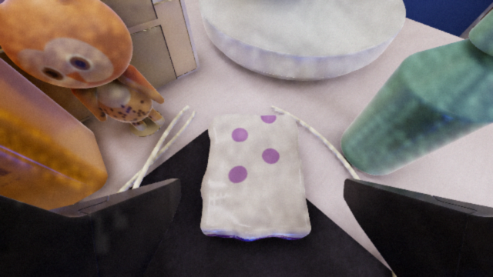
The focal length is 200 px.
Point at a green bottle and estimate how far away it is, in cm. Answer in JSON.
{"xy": [391, 131], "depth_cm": 10.0}
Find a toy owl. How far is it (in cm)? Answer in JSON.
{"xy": [55, 40], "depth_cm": 7.8}
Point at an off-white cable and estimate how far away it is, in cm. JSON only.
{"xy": [150, 158], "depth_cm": 13.0}
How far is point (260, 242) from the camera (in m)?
0.113
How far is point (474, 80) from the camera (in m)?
0.073
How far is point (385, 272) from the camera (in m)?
0.106
